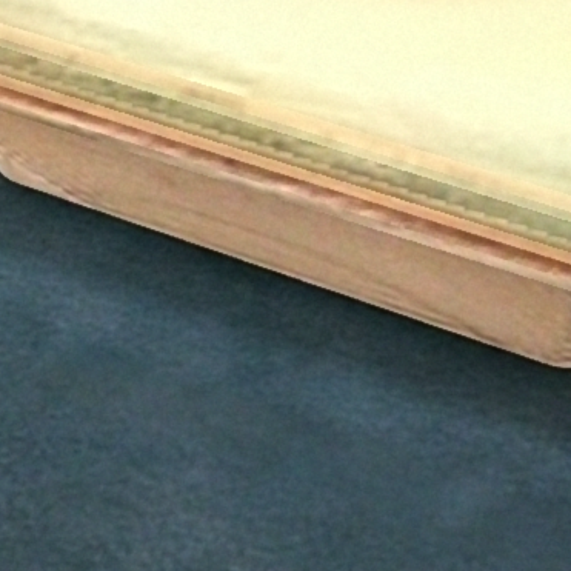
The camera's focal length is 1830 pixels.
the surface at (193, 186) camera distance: 14.4 inches
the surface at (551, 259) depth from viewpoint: 12.7 inches
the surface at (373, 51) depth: 13.7 inches
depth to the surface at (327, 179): 13.1 inches
